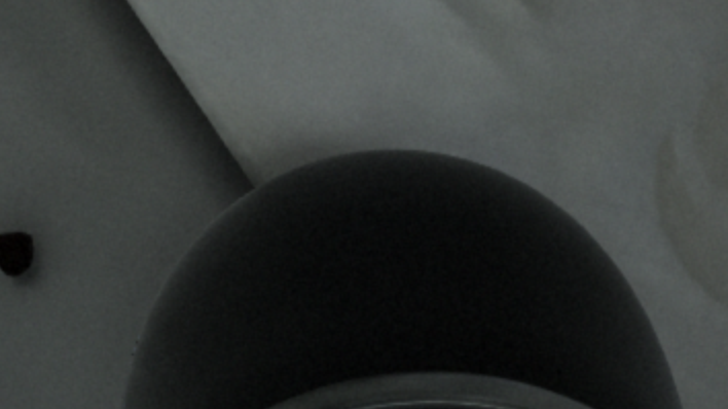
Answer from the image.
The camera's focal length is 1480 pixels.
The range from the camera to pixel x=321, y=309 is 18.7 cm.
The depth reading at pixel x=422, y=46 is 25.5 cm.
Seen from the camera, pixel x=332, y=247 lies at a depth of 20.2 cm.
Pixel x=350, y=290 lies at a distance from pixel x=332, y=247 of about 1.4 cm.
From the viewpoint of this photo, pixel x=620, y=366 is 18.9 cm away.
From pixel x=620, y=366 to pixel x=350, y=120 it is 8.1 cm.
